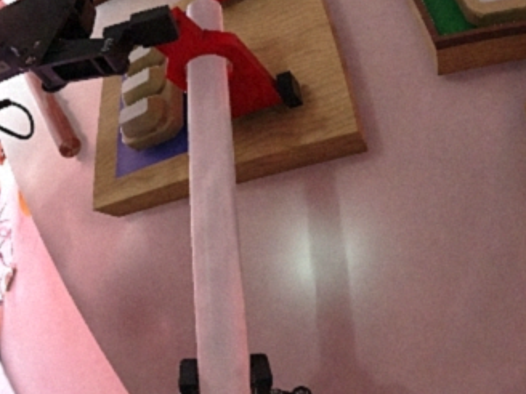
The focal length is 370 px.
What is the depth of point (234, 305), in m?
0.16
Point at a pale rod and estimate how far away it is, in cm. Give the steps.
Pixel: (207, 156)
Opposite edges: (192, 248), (240, 245)
Size in pixels = √((240 − 192)² + (248 − 245)²) = 48 px
Actual size ≈ 2.1 cm
Depth = focal length × actual size ÷ size in pixels = 370 × 2.1 ÷ 48 = 16.2 cm
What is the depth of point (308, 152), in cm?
23.5
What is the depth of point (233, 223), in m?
0.17
